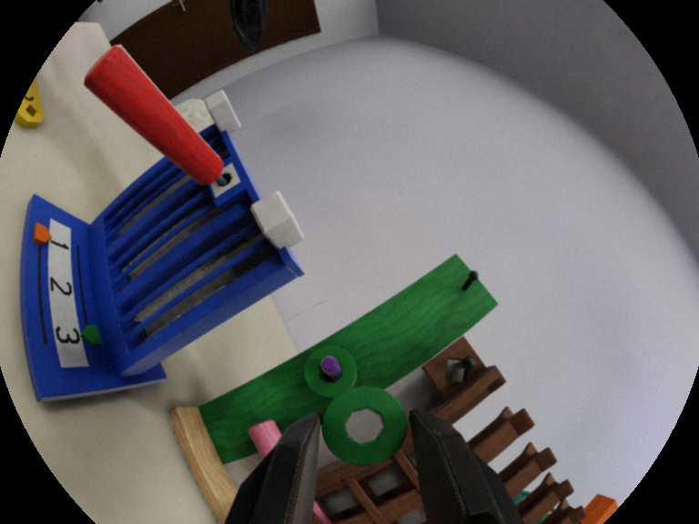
Need the farther of the green ring at (397, 422) and the spot at (322, 442) from the camera.
the spot at (322, 442)
Need the farther of the spot at (378, 97) and the spot at (369, 424) from the camera.
the spot at (378, 97)
Need the farther of the spot at (424, 255) and the spot at (280, 128) from the camera.
the spot at (280, 128)
